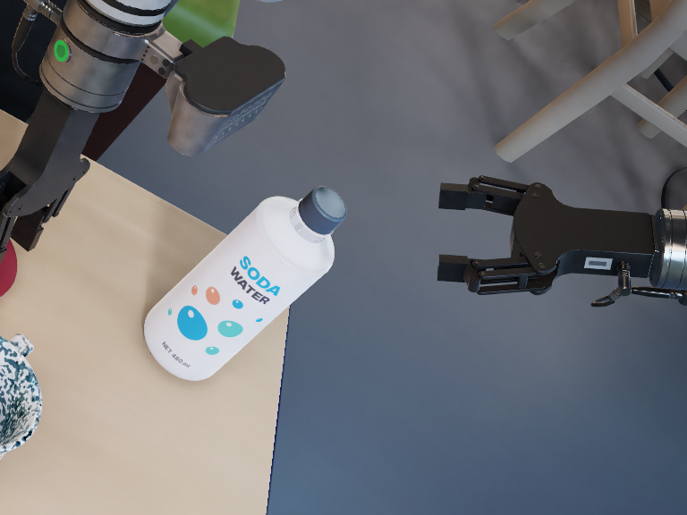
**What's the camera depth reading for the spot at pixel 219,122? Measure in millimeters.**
The spot at pixel 219,122 sits about 968mm away.

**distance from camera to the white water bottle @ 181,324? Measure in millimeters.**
It's about 1188mm away.

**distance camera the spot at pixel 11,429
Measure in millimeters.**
It's about 1011mm away.

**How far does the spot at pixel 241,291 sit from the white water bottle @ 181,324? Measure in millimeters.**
About 64mm apart.

